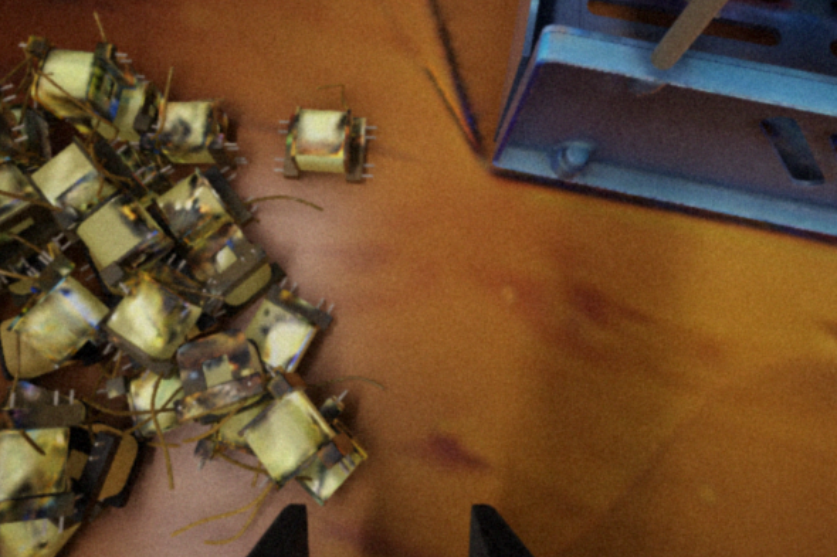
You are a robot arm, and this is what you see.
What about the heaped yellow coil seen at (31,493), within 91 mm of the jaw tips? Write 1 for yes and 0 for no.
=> 1
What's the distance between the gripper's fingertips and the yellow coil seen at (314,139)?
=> Measured at the fingertips, my distance to the yellow coil seen at (314,139) is 0.087 m.
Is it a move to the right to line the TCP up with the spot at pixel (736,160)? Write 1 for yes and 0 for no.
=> 1
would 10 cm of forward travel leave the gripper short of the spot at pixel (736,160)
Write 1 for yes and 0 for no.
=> 0
